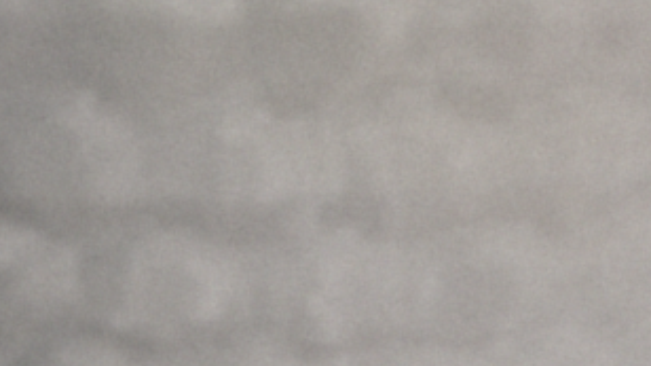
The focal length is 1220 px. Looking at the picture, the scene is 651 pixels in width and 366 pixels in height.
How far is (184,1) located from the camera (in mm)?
46

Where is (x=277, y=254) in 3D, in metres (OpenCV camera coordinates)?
(-0.002, 0.003, 0.050)

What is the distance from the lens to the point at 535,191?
5.1 centimetres

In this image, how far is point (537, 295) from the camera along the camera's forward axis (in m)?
0.053

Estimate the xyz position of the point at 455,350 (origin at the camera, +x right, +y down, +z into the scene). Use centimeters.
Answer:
(0.6, 0.7, 5.3)

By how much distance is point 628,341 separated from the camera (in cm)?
5.6

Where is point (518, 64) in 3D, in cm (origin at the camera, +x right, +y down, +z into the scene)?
(0.8, -0.5, 4.9)

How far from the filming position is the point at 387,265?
2.00 inches

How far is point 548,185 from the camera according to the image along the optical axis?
5.1 cm

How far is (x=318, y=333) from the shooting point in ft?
0.168

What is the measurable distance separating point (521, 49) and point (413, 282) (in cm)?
1.1

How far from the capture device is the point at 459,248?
0.051 metres

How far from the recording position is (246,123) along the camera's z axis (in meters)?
0.048
